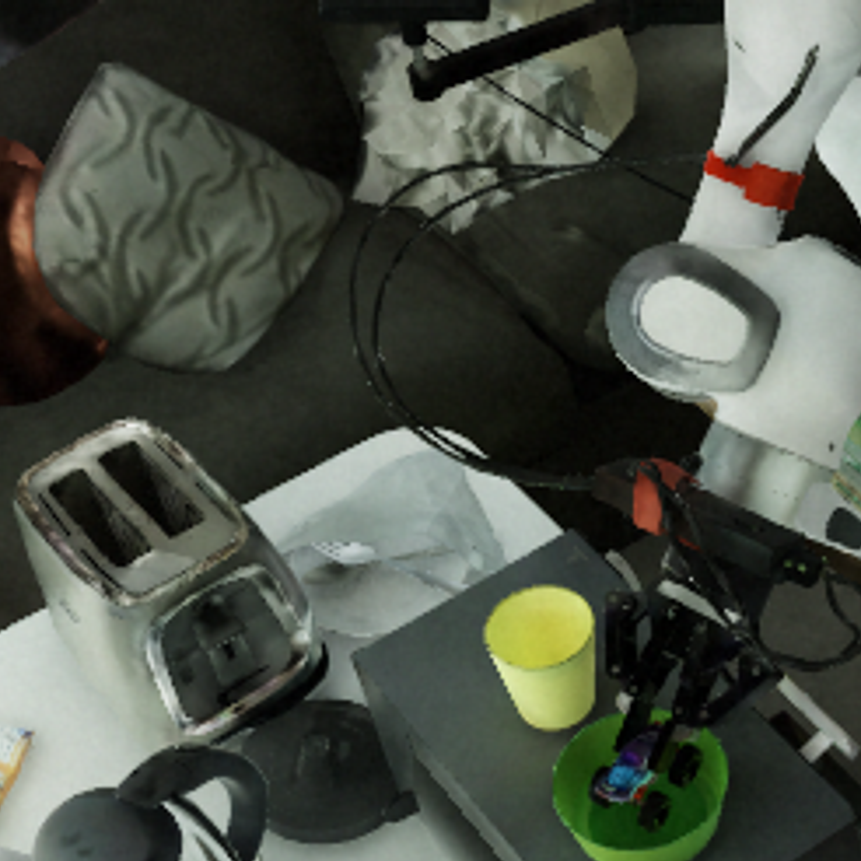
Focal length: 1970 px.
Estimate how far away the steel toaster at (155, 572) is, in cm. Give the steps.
Physical size ≈ 28.8 cm
Endpoints: (70, 444), (256, 724)
Apparent size = √((256 − 70)² + (724 − 444)²) = 336 px
Depth = focal length × physical size ÷ apparent size = 1970 × 28.8 ÷ 336 = 168.9 cm
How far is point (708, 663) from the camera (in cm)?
128.6
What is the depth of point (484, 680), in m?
1.444
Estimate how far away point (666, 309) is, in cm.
123.2
